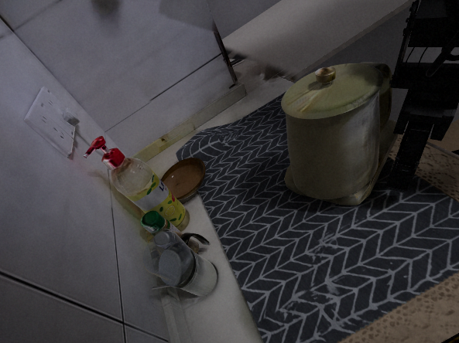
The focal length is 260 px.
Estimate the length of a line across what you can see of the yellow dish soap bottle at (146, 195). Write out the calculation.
Actual size ≈ 7.2 cm
Edges: (137, 205), (161, 181)
Size in the image = √((161 - 137)² + (205 - 181)²) = 34 px
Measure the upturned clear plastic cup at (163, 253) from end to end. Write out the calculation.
Actual size ≈ 7.8 cm
Edges: (150, 240), (183, 273)
Size in the image = √((183 - 150)² + (273 - 240)²) = 47 px
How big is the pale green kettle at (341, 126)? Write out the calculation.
Actual size ≈ 19.8 cm
Edges: (332, 65), (352, 193)
Size in the image = √((352 - 332)² + (193 - 65)²) = 130 px
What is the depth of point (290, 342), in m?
0.362
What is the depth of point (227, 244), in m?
0.508
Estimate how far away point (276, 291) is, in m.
0.415
